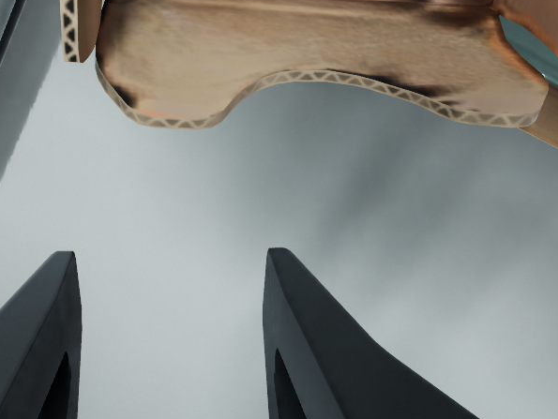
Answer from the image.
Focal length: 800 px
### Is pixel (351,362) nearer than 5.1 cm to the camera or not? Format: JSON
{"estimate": false}

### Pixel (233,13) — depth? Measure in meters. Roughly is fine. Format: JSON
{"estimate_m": 0.20}

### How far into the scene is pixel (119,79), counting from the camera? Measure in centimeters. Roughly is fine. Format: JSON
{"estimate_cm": 17}

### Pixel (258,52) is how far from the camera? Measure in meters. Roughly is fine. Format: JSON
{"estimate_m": 0.19}

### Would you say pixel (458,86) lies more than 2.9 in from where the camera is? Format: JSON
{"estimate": true}

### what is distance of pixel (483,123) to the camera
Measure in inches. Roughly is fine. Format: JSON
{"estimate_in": 7}

